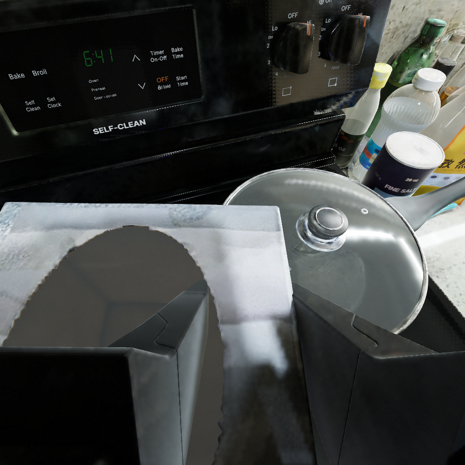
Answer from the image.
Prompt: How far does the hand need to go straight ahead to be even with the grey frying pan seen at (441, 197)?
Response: Around 29.2 centimeters

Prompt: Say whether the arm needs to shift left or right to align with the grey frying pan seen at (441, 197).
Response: Right

